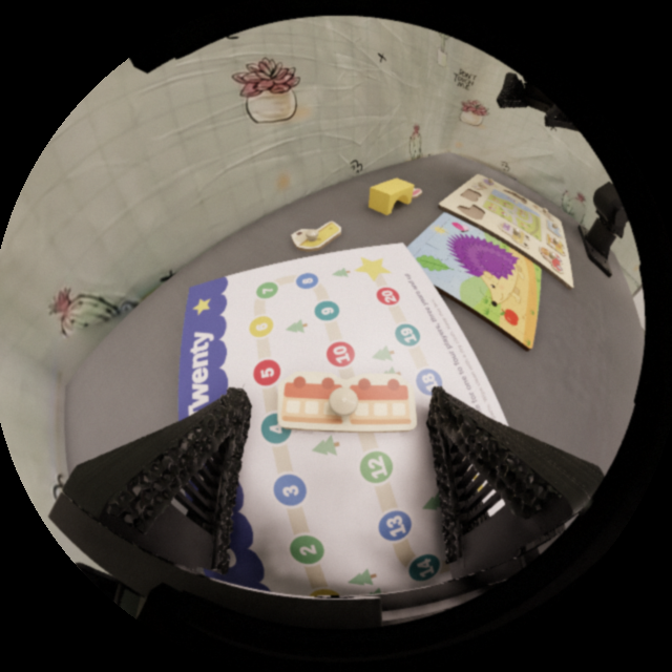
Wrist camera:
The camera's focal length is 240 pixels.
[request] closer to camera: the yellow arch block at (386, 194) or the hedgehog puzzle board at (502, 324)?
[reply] hedgehog puzzle board
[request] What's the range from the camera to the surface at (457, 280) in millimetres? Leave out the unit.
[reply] 187
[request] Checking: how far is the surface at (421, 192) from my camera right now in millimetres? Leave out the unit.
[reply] 289
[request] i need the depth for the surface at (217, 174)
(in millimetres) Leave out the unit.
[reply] 178
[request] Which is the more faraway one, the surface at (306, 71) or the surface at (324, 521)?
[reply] surface at (306, 71)
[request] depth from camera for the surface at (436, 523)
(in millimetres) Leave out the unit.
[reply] 74
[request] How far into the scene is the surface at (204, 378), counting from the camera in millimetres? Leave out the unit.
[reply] 111
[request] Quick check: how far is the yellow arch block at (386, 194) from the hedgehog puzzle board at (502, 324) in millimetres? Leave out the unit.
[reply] 182
